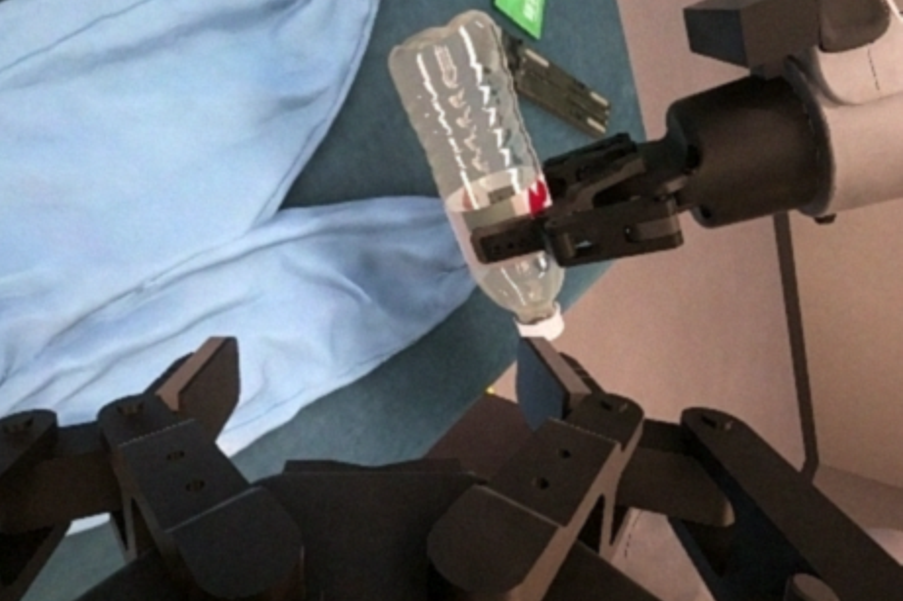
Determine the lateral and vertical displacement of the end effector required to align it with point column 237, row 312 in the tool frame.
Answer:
left: 12.1 centimetres and down: 6.4 centimetres
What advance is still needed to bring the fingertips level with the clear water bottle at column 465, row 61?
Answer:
11.7 centimetres
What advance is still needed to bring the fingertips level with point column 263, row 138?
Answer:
25.4 centimetres
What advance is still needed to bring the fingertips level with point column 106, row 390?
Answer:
16.0 centimetres
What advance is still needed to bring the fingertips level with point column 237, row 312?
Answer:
22.9 centimetres
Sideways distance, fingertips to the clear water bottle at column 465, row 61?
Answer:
right: 4.3 centimetres
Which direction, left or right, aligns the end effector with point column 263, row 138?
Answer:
left
